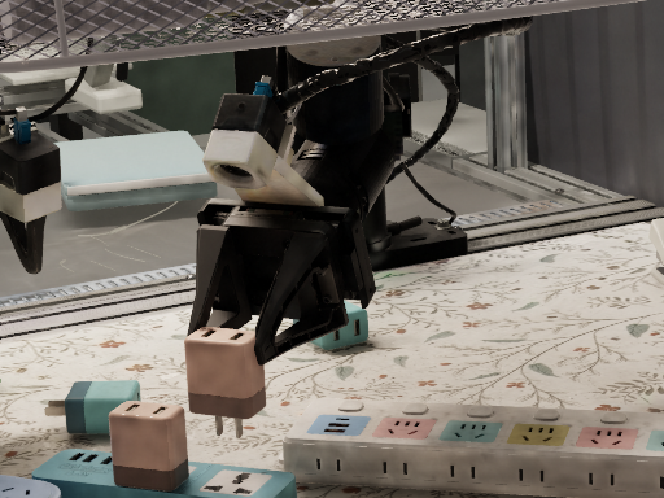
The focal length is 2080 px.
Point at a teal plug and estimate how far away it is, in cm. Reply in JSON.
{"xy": [96, 398], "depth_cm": 138.8}
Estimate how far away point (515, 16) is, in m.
0.895
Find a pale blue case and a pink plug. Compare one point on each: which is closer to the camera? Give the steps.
Pale blue case: at (184, 192), depth: about 199.2 cm
Pink plug: at (219, 389), depth: about 117.9 cm
Depths: 117.9 < 199.2
Answer: pink plug
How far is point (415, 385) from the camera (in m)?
1.462
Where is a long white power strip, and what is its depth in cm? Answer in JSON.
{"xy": [629, 453], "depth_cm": 123.7}
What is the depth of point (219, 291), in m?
1.243
